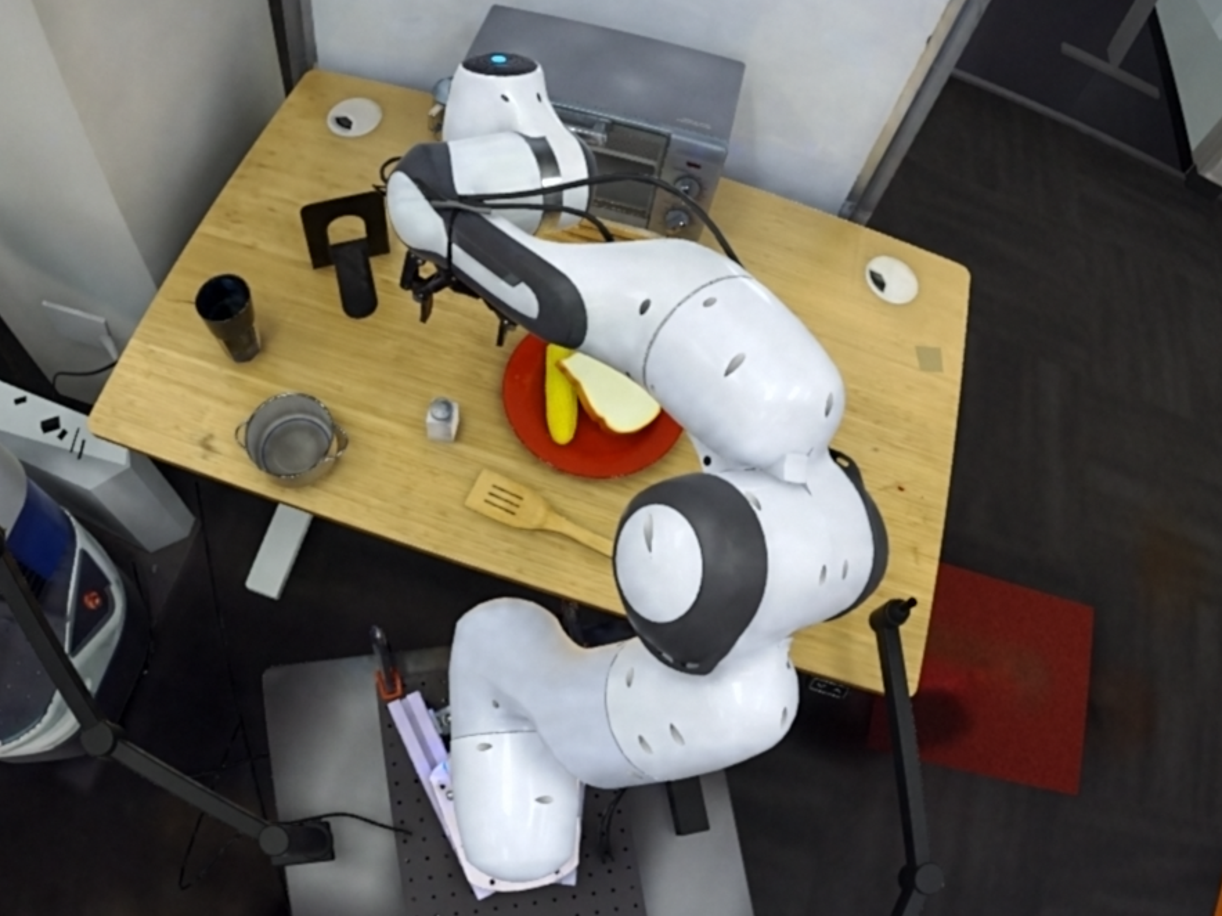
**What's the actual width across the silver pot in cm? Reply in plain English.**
roughly 12.0 centimetres

